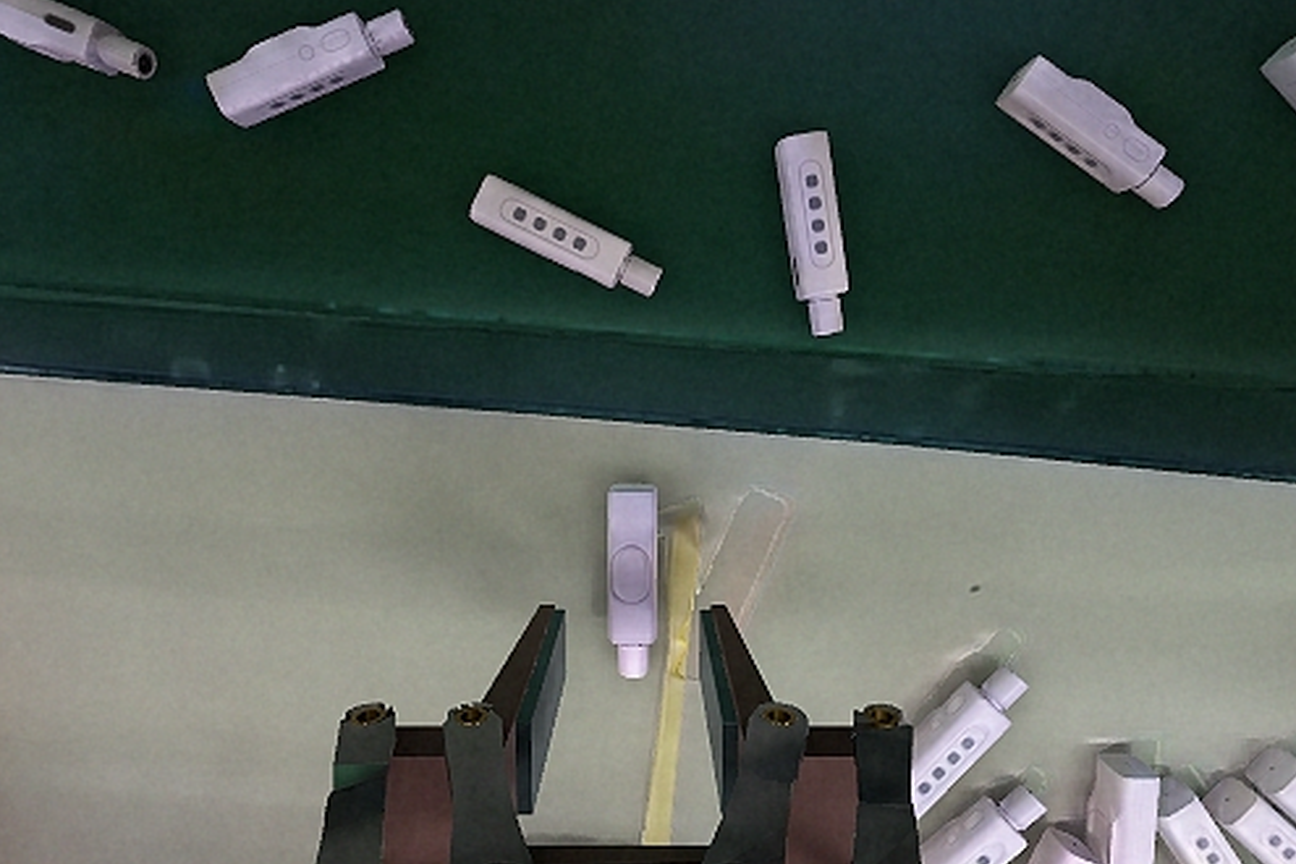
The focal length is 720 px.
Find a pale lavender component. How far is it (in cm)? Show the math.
Pixel: (632, 564)
Opposite edges: (632, 485), (632, 678)
Span in pixels = 678 − 485 = 193 px
Real span ≈ 5.8 cm
Distance from the camera = focal length × real span / span in pixels = 720 × 5.8 / 193 = 21.6 cm
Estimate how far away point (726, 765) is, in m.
0.137
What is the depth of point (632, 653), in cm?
21.1
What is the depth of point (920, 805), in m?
0.214
